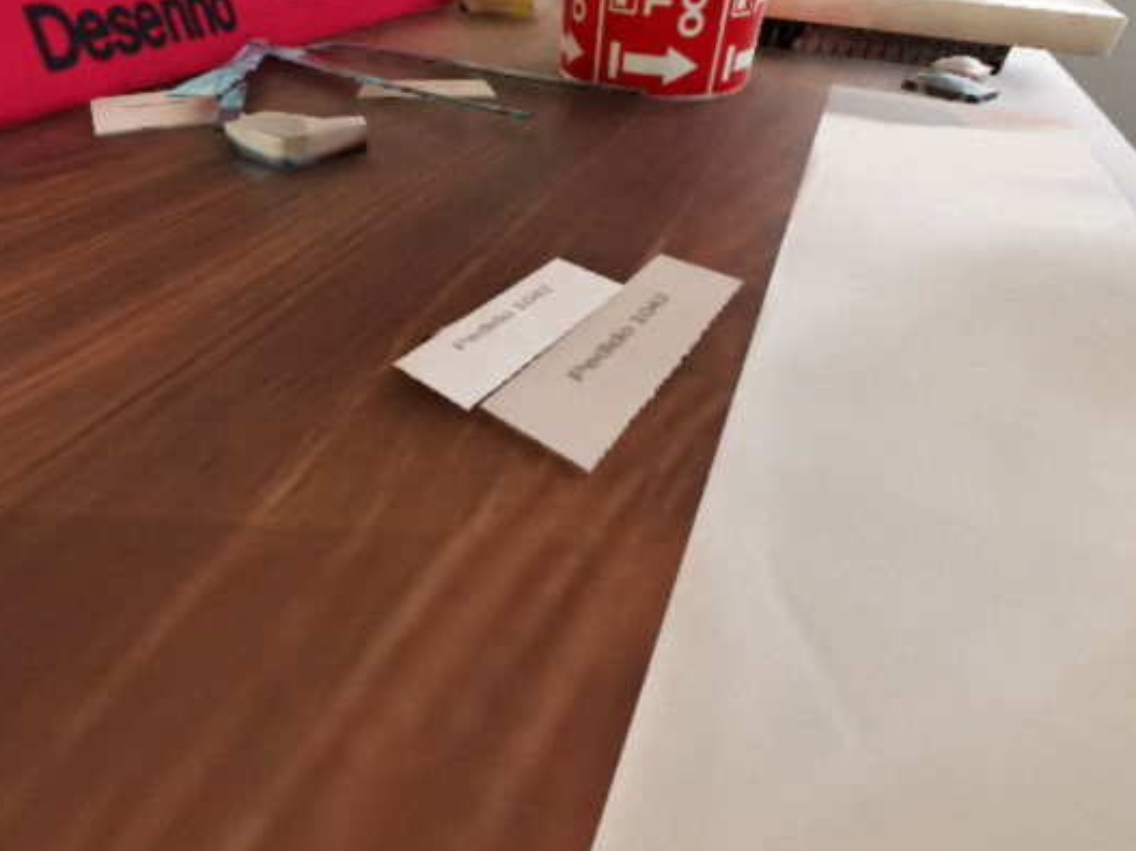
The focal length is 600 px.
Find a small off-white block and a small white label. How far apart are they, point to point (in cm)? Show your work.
Small off-white block: pixel (287, 138), depth ≈ 19.3 cm
Small white label: pixel (481, 341), depth ≈ 12.5 cm
Gap in the image plane ≈ 9.8 cm
Depth gap = 19.3 − 12.5 = 6.8 cm
Straight-line distance = √(gap in the image plane² + depth gap²) = √(9.8² + 6.8²) = 11.9 cm
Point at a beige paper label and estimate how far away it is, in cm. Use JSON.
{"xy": [619, 365], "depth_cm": 12.5}
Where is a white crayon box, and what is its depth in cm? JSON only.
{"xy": [1012, 11], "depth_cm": 29.9}
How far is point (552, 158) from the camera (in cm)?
21.6
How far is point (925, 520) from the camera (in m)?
0.097
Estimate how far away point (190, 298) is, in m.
0.141
